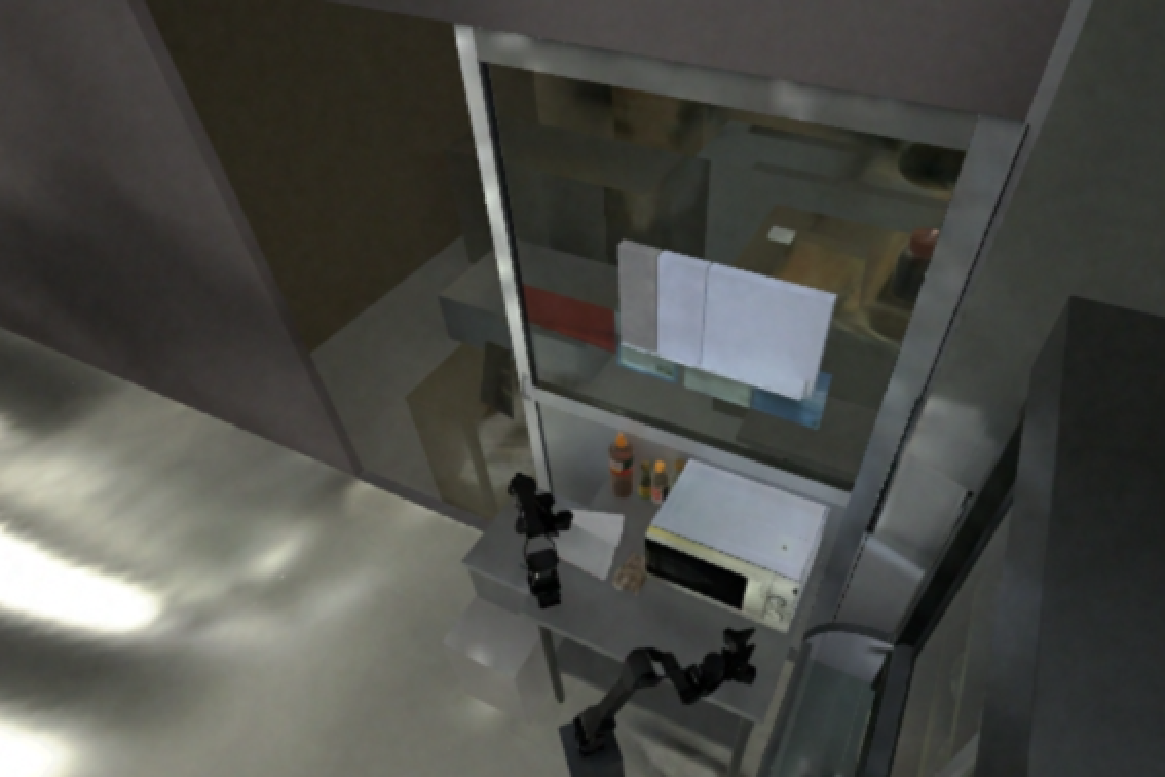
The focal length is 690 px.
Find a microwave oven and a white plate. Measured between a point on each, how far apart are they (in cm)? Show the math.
Microwave oven: pixel (753, 531), depth ≈ 197.9 cm
White plate: pixel (574, 541), depth ≈ 216.1 cm
Difference across the image ≈ 54.2 cm
Depth difference = 216.1 − 197.9 = 18.2 cm
Distance = √(difference across the image² + depth difference²) = √(54.2² + 18.2²) = 57.2 cm
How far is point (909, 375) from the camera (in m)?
1.643
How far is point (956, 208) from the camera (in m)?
1.342
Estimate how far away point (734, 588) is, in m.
1.972
